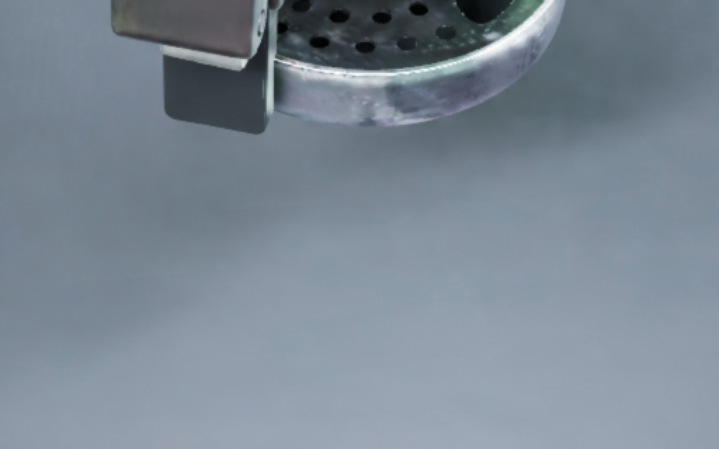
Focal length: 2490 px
- depth at the round perforated dish seen at (407, 94): 50.3 centimeters
- the spot at (680, 383) depth value: 55.9 centimeters
- the spot at (193, 141) depth estimate: 60.7 centimeters
- measured depth of the spot at (346, 254): 58.3 centimeters
- depth to the spot at (378, 399): 55.4 centimeters
- depth of the spot at (378, 397): 55.4 centimeters
